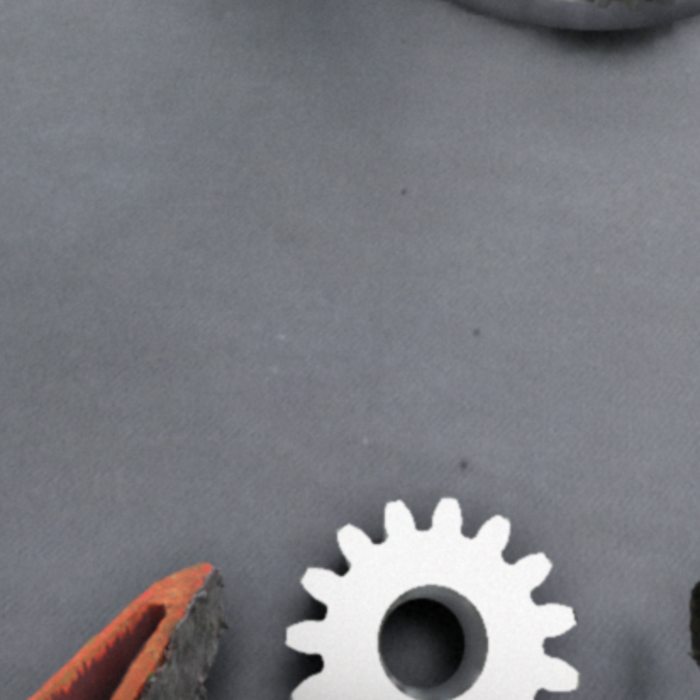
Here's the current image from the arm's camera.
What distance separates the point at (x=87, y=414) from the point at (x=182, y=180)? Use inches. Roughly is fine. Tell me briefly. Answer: The distance of the point at (x=87, y=414) from the point at (x=182, y=180) is about 2 in.
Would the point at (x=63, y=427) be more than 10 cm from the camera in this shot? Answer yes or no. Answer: Yes
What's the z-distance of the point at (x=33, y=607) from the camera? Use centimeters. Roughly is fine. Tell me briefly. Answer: The distance between the lens and the point at (x=33, y=607) is 12 cm.
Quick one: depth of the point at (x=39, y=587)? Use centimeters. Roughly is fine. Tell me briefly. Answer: In camera coordinates, the point at (x=39, y=587) has a depth of 12 cm.
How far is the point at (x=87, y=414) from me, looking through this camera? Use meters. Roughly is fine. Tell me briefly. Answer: The point at (x=87, y=414) lies at roughly 0.13 m from the camera.
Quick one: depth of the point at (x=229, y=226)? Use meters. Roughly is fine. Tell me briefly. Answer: The point at (x=229, y=226) lies at roughly 0.15 m from the camera.
